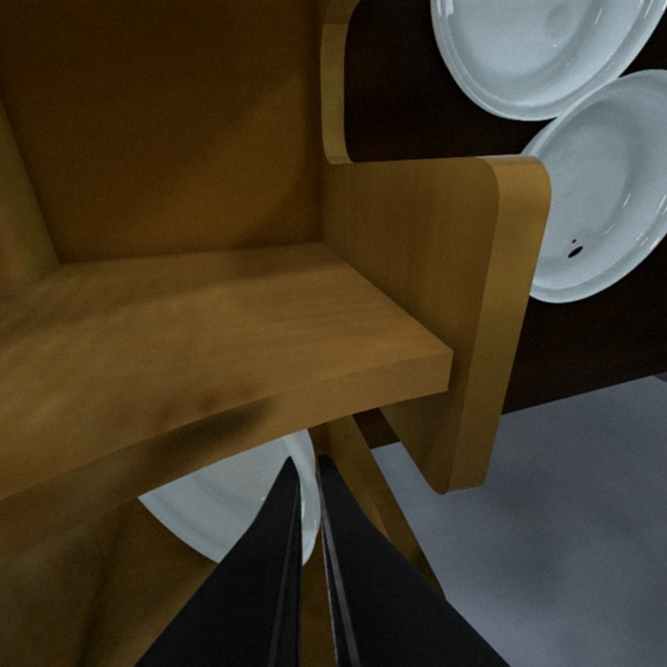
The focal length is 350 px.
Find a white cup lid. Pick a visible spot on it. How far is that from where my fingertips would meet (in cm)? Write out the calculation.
Where the fingertips would meet: at (308, 471), depth ≈ 10.4 cm
White cup lid: at (649, 128), depth ≈ 14.9 cm
Forward = object depth - fingertip depth = 14.9 - 10.4 = 4.5 cm
Right of the fingertips ≈ 14.7 cm
Down from the fingertips ≈ -12.9 cm
Distance = sqrt(forward^2 + right^2 + down^2) = sqrt(4.5^2 + 14.7^2 + (-12.9)^2) = 20.1 cm
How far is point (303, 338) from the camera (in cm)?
6.6
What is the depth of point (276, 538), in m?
0.063
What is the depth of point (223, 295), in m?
0.090
